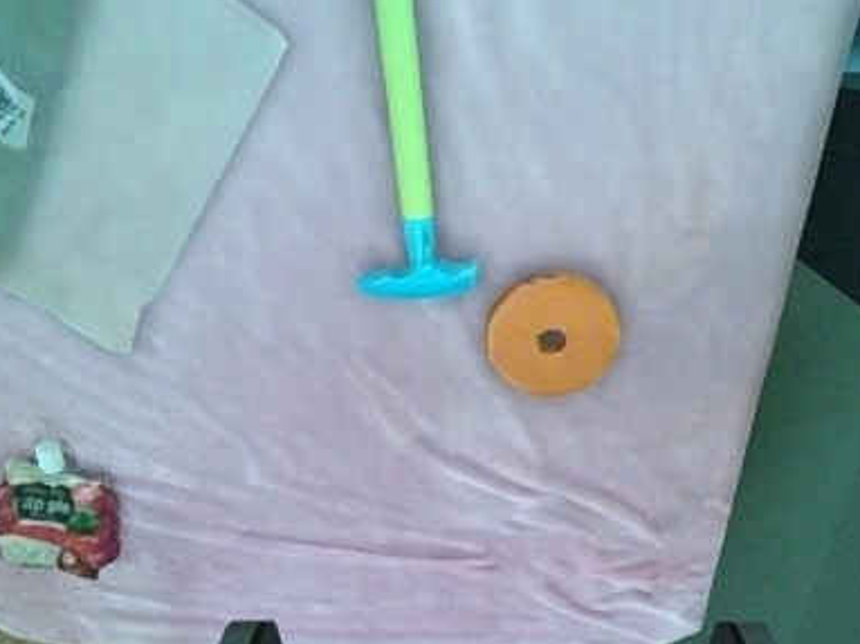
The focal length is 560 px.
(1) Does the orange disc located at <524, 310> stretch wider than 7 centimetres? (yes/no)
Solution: Yes
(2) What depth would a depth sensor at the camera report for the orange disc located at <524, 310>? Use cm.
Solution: 35.9 centimetres
